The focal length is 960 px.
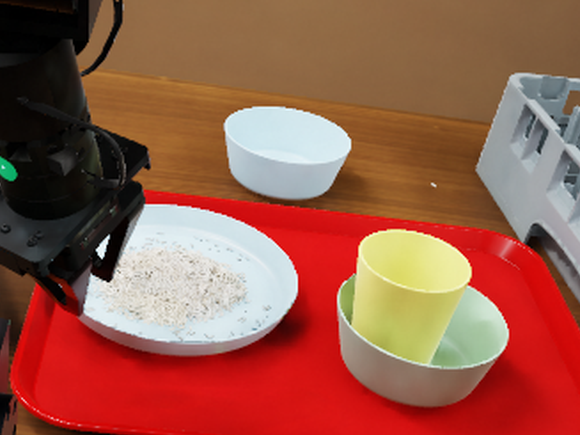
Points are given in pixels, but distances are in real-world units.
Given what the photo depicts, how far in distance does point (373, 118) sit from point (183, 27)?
236 millimetres

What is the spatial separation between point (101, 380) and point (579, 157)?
44.4 centimetres

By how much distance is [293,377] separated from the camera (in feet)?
2.161

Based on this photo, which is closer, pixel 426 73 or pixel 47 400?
pixel 47 400

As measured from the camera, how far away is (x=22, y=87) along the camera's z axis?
0.454m

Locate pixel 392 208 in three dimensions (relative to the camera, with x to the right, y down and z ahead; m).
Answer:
(0.097, -0.008, 0.911)

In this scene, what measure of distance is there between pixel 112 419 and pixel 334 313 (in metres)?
0.211

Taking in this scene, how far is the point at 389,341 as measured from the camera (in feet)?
2.123

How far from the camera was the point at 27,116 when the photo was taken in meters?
0.466

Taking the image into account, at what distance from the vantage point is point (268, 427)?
0.611 m

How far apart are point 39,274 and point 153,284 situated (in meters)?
0.199

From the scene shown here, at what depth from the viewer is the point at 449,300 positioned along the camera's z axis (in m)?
0.631

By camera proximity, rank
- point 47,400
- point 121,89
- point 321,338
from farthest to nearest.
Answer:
1. point 121,89
2. point 321,338
3. point 47,400

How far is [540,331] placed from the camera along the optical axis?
762 millimetres

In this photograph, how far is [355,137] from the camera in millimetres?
1039

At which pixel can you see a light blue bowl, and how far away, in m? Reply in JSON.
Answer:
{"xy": [258, 142], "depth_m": 0.952}

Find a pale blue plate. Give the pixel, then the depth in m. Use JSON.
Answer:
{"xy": [263, 254], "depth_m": 0.772}

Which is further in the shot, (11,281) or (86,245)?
(11,281)

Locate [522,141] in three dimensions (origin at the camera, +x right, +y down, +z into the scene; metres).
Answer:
(0.222, -0.073, 0.934)
